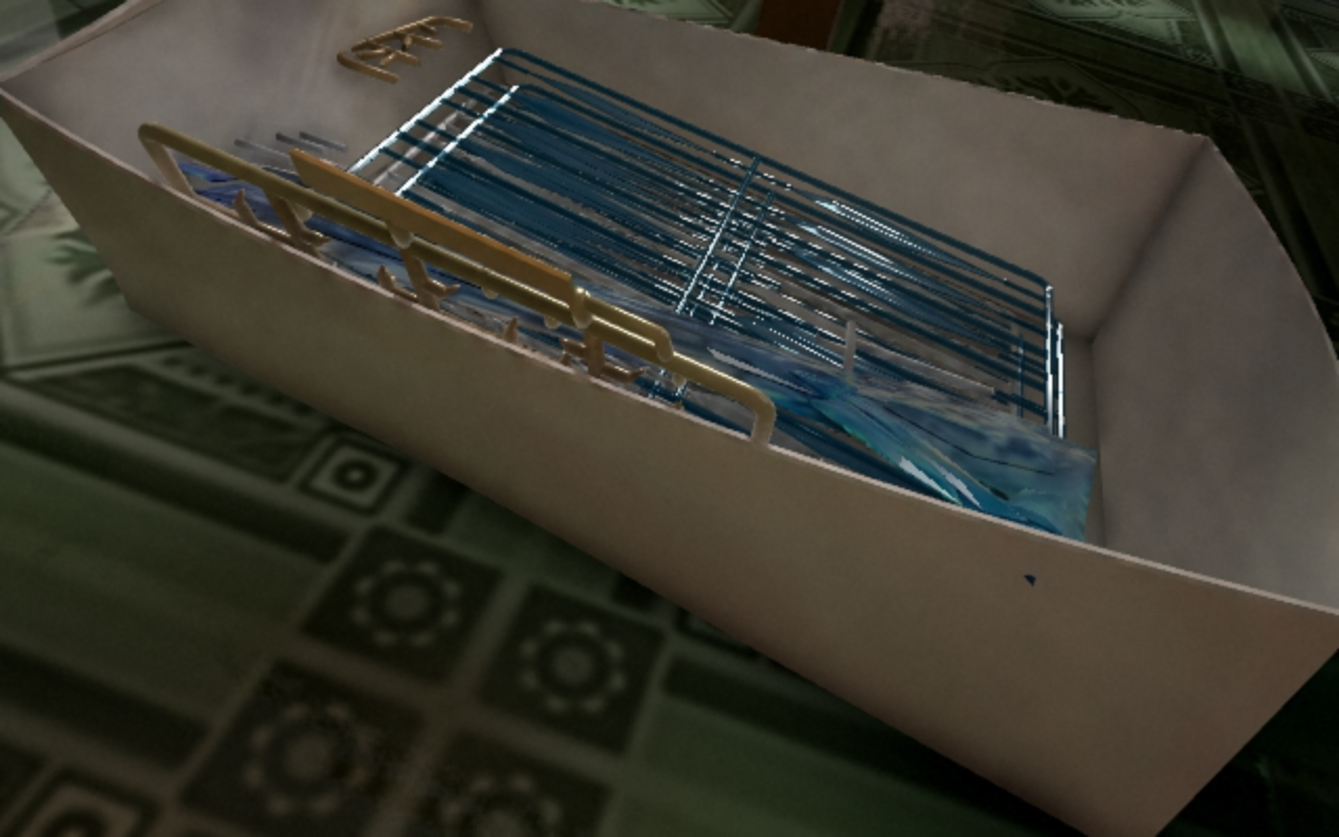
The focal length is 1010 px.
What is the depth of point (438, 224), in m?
0.182
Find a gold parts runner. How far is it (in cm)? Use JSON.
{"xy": [655, 350], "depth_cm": 18.9}
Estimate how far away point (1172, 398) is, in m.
0.320
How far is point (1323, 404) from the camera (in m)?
0.247
